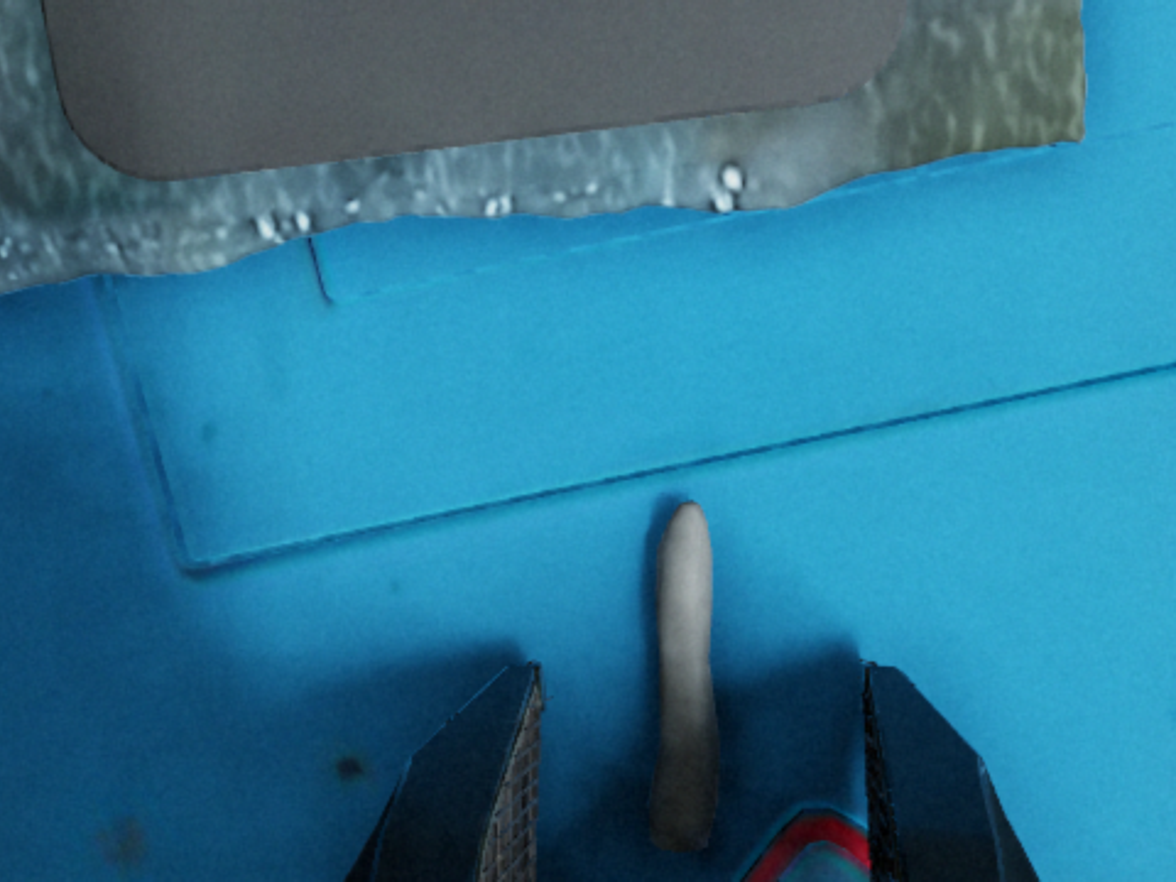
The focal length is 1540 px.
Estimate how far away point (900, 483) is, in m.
0.143
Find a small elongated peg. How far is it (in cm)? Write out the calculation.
Location: (697, 787)
Edge pixels: (681, 852), (693, 502)
Apparent size = √((693 − 681)² + (852 − 502)²) = 350 px
True size ≈ 3.3 cm
Depth = focal length × true size ÷ apparent size = 1540 × 3.3 ÷ 350 = 14.5 cm
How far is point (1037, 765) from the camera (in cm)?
14.7
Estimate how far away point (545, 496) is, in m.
0.143
